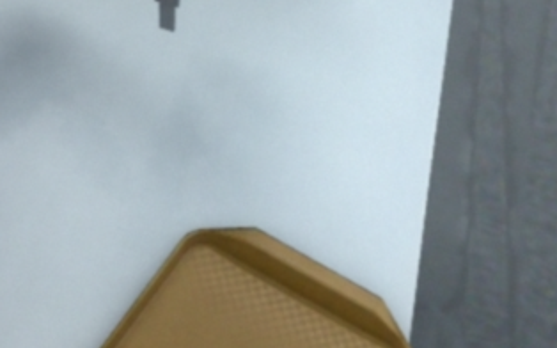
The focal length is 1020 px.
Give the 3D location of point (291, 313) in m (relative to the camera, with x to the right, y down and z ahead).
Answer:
(0.016, 0.163, 1.198)

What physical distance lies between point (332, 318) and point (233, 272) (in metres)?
0.130

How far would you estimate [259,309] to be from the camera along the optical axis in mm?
1196

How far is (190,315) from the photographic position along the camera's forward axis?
1.182m

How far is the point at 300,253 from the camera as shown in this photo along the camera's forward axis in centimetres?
120.9

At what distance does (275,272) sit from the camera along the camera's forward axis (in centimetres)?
121.1

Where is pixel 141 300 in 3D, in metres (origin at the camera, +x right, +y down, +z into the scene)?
(-0.157, 0.145, 1.171)

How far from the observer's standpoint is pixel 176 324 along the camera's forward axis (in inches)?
46.23

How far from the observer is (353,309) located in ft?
3.892

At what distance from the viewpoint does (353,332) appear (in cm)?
119.4

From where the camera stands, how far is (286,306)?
3.944 feet

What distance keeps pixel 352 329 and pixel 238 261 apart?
0.158 m

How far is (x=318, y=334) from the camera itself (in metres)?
1.187

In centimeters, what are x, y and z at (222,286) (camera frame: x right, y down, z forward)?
(-6.6, 13.3, 120.6)
